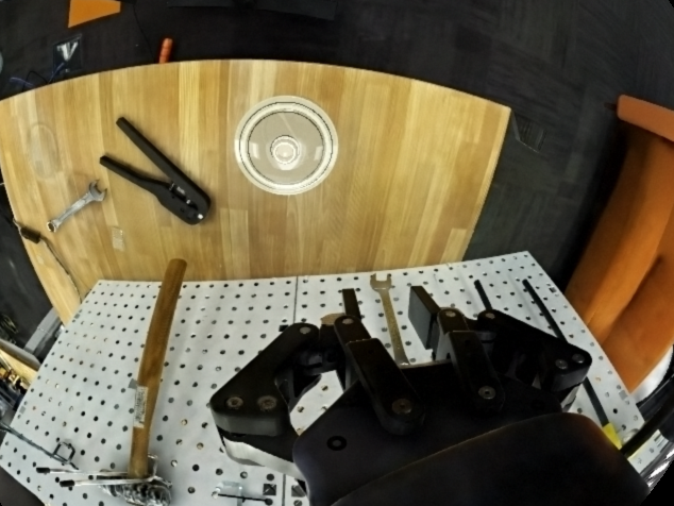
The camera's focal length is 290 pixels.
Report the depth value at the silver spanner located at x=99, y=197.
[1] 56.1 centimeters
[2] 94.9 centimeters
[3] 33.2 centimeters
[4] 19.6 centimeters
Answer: 3
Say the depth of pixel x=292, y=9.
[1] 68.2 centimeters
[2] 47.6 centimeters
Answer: 1
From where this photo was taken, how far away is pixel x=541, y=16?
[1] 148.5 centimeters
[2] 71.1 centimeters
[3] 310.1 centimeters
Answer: 2
